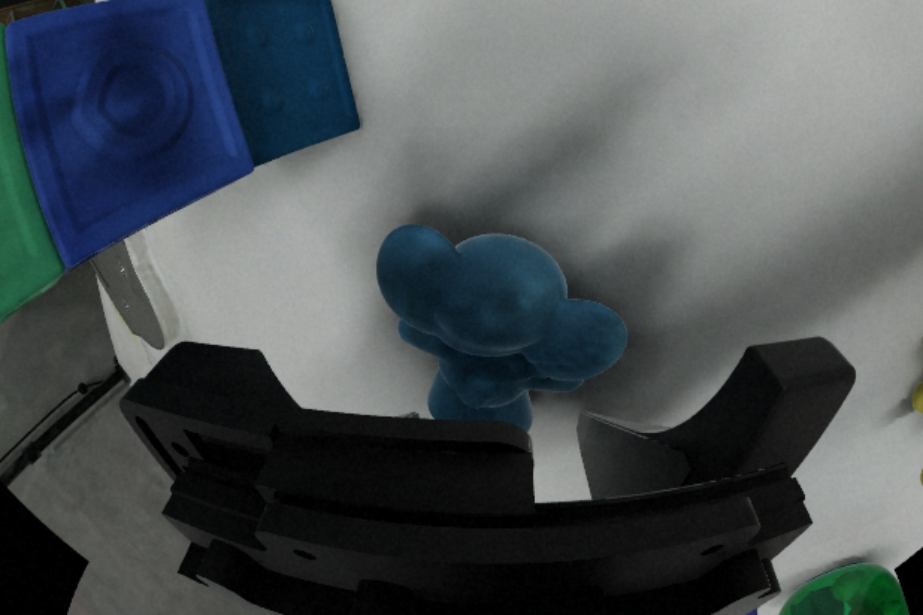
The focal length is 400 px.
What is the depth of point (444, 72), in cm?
11.4
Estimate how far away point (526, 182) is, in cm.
12.2
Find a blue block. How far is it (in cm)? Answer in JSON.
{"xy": [114, 126], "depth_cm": 5.4}
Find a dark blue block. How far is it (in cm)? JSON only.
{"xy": [291, 60], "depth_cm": 10.1}
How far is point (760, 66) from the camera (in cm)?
7.9
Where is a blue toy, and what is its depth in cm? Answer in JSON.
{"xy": [475, 312], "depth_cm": 10.1}
